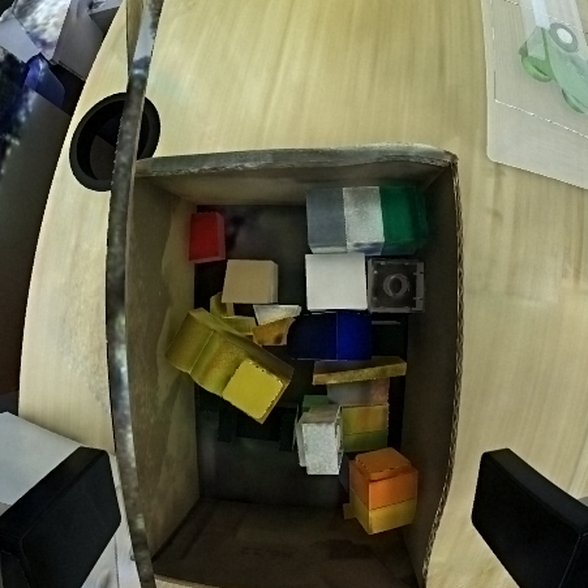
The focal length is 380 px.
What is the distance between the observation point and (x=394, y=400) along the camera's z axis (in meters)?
0.26

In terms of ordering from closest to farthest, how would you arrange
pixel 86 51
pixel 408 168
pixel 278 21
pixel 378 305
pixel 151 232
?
pixel 408 168, pixel 151 232, pixel 378 305, pixel 278 21, pixel 86 51

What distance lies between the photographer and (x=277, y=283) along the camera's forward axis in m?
0.26

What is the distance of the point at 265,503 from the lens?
26.8cm

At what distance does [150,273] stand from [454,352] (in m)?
0.16

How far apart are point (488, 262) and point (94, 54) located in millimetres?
920

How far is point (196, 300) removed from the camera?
27.3cm

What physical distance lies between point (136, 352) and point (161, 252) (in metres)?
0.06

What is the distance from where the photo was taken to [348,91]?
267 millimetres

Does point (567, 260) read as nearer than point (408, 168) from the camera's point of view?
No

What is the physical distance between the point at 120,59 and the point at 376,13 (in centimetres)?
24.0

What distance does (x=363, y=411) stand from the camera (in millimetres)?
233

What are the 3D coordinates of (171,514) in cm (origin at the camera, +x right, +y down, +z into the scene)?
(-8.0, 14.8, 21.6)

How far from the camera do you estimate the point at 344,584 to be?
17.0cm

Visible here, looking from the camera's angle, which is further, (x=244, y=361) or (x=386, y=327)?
(x=386, y=327)

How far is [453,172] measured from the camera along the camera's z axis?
0.517 ft

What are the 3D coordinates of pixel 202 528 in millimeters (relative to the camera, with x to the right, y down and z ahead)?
(-62, 163, 224)
